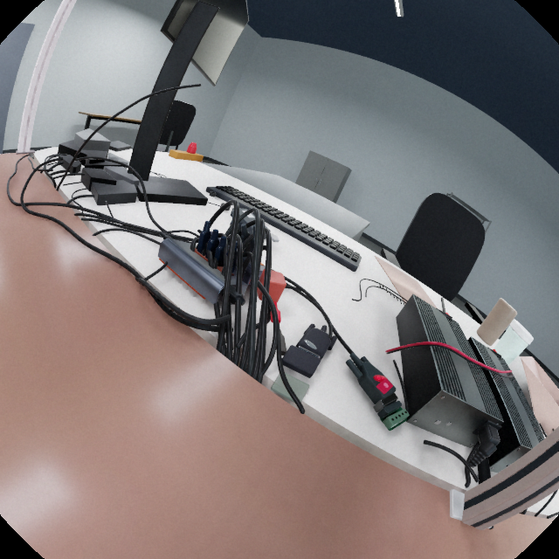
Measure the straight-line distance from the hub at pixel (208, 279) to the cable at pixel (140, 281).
2.8 in
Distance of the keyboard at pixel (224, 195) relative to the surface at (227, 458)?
23.0 in
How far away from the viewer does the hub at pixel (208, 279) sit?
9.2 in
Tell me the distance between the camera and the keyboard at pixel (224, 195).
23.6 in
